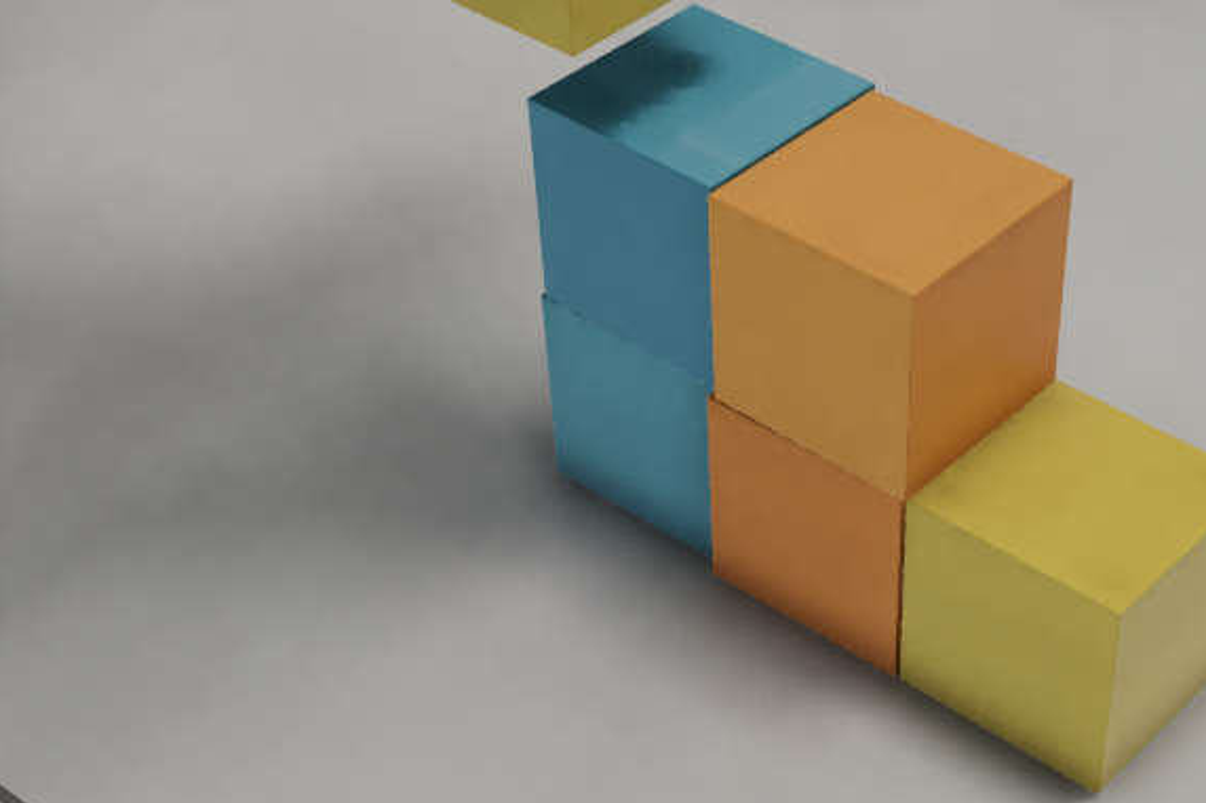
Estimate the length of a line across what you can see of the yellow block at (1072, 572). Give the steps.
Actual span ≈ 5.6 cm
Edges: (982, 726), (1157, 430)
Apparent span = √((1157 - 982)² + (726 - 430)²) = 344 px
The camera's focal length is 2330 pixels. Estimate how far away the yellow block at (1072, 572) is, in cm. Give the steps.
Distance = focal length · actual span / apparent span = 2330 · 5.6 / 344 = 37.9 cm
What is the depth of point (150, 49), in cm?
54.2
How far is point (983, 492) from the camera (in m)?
0.364
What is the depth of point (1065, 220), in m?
0.362
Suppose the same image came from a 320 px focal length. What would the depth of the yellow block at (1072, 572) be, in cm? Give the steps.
Distance = focal length · actual span / apparent span = 320 · 5.6 / 344 = 5.2 cm
